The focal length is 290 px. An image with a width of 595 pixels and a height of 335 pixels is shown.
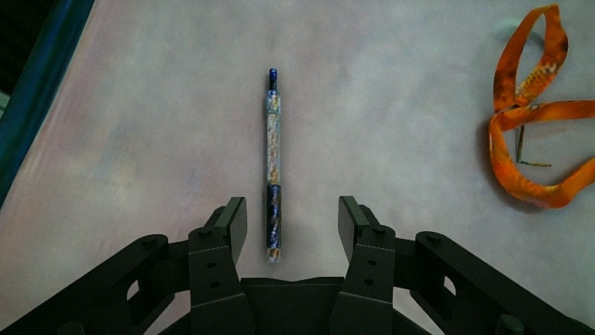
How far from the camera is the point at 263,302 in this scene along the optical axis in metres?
0.075

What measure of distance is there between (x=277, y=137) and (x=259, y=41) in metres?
0.086

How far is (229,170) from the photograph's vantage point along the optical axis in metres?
0.209

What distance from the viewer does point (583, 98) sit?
228mm

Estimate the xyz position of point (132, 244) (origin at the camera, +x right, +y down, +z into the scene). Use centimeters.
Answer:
(-5.8, 2.7, 10.2)

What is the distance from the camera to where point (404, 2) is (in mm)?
244

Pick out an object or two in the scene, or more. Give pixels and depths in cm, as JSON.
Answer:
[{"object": "orange lanyard", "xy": [534, 132], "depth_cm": 22.0}]

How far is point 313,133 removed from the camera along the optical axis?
0.711 ft

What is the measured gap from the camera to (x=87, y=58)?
216 mm

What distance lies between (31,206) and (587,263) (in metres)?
0.381

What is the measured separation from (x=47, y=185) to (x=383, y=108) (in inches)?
9.62

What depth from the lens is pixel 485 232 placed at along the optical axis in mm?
203

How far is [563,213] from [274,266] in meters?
0.210

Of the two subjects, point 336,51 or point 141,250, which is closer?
point 141,250

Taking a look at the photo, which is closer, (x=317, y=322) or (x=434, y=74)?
(x=317, y=322)

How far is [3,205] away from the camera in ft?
0.630

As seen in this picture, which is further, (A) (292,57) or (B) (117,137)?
(A) (292,57)

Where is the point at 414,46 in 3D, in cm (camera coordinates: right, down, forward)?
(9.5, -9.8, 23.5)
